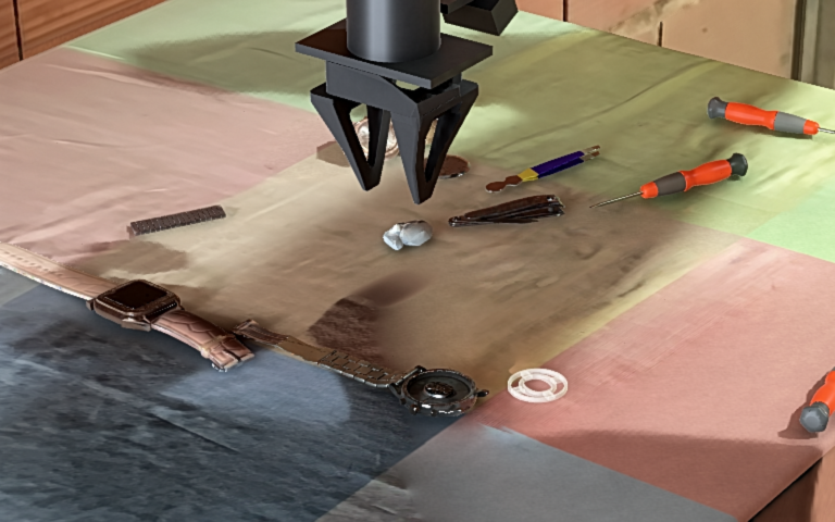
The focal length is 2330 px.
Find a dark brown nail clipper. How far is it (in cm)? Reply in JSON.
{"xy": [505, 212], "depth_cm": 158.8}
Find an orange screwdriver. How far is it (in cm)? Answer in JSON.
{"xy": [820, 406], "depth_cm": 134.1}
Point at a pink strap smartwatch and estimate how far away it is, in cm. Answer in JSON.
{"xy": [131, 297], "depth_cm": 147.5}
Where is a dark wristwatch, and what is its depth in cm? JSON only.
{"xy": [433, 398], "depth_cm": 137.1}
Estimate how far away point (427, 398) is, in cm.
137.0
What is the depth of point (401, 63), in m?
1.39
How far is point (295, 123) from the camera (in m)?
1.75
